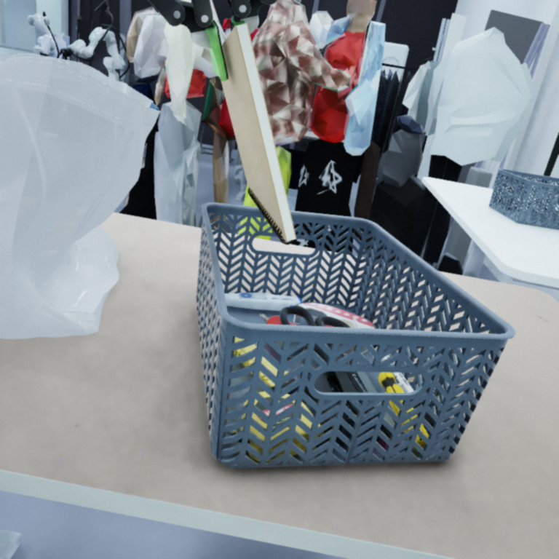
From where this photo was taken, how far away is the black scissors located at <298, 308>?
Approx. 52.1cm.
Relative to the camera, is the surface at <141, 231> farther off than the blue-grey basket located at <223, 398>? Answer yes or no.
Yes.
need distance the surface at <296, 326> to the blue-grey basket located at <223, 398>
Approx. 7.6cm.
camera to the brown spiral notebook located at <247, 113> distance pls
Approx. 33.7cm.
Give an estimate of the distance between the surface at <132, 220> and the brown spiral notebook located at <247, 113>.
Approx. 57.0cm.
